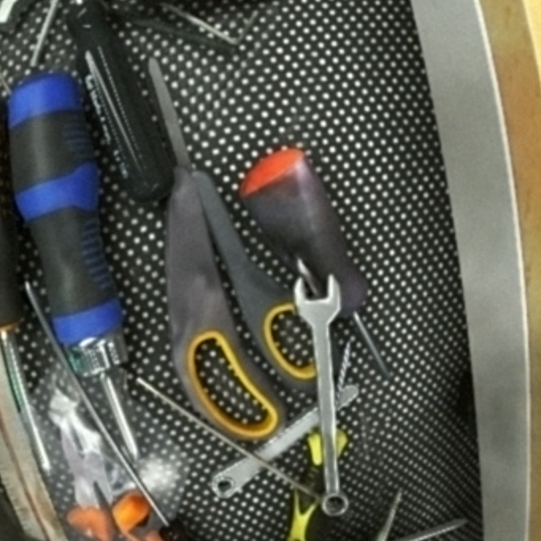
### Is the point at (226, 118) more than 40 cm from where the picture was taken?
No

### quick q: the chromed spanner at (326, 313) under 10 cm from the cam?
No

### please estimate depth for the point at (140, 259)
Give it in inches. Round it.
8 in

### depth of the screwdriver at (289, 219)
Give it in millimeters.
200 mm

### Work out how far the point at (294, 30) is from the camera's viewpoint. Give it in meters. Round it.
0.22 m

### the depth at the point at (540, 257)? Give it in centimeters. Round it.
13 cm

